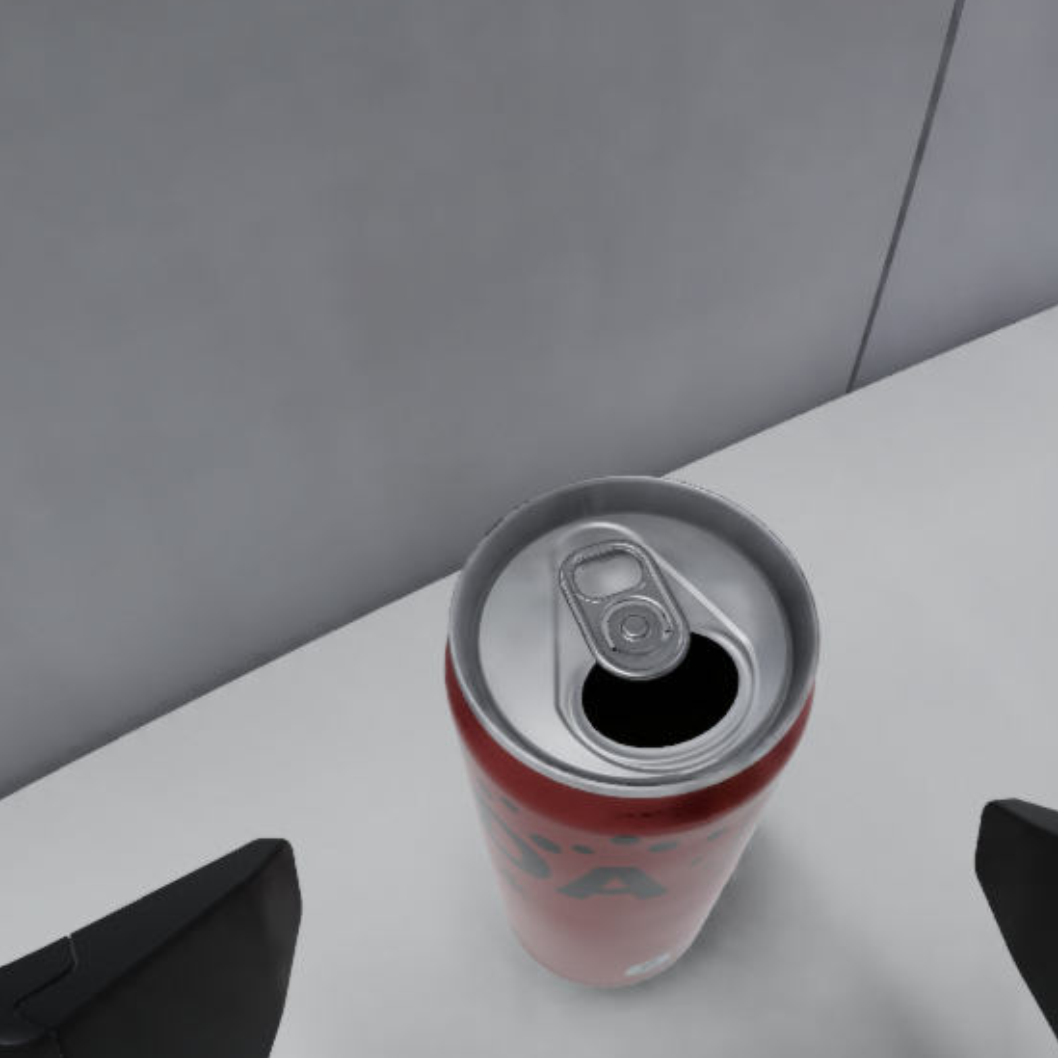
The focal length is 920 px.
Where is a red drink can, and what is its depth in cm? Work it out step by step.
Pixel: (609, 588)
Edge pixels: (447, 636), (768, 802)
Apparent size = √((768 − 447)² + (802 − 636)²) = 361 px
Real size ≈ 5.2 cm
Distance from the camera = focal length × real size ÷ apparent size = 920 × 5.2 ÷ 361 = 13.3 cm
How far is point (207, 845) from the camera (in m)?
0.260
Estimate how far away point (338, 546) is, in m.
0.281
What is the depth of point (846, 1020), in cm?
23.5
